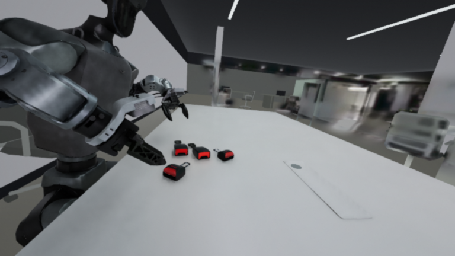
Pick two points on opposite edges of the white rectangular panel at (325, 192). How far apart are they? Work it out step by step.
Actual size ~ 28.8 cm
Endpoints: (285, 160), (358, 218)
Size in pixels = sqrt((358 - 285)**2 + (218 - 160)**2) = 93 px
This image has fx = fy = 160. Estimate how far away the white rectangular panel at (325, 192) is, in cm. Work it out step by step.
Depth = focal length * actual size / size in pixels = 160 * 28.8 / 93 = 49.5 cm
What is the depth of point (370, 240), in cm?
32.9
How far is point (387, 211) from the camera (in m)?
0.422
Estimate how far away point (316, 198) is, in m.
0.442
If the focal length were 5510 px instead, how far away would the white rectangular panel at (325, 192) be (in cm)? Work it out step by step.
Depth = focal length * actual size / size in pixels = 5510 * 28.8 / 93 = 1706.3 cm
